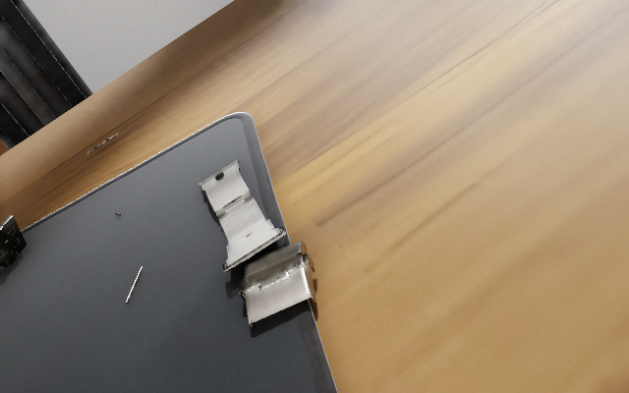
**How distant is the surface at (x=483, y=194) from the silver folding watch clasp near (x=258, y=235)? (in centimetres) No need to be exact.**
8 centimeters

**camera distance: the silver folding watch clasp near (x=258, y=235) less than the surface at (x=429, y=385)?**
no

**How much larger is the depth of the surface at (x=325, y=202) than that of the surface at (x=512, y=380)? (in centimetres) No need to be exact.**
9 centimeters

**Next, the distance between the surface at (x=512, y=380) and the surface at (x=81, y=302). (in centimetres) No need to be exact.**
18 centimeters

